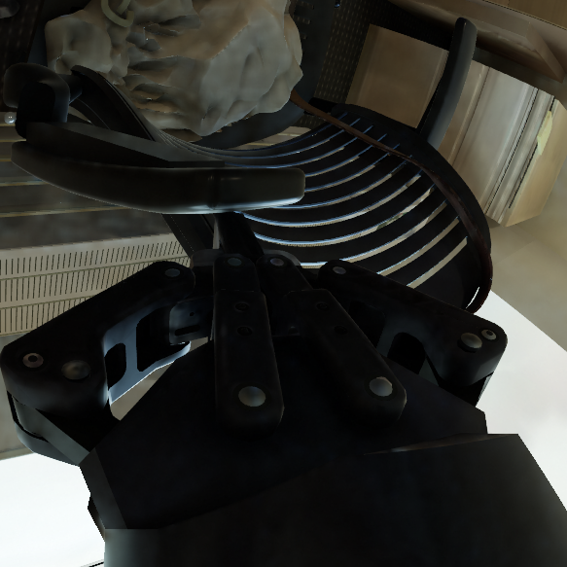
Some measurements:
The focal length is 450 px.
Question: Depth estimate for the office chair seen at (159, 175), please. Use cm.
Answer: The depth is 14.1 cm.

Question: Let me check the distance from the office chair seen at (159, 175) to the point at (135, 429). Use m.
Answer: 0.093 m

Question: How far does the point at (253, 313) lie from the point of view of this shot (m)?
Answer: About 0.099 m from the camera.

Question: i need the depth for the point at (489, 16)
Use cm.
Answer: Estimated at 98.1 cm.

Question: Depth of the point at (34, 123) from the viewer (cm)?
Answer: It's 25.6 cm away.

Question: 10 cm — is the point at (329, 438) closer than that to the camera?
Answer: yep

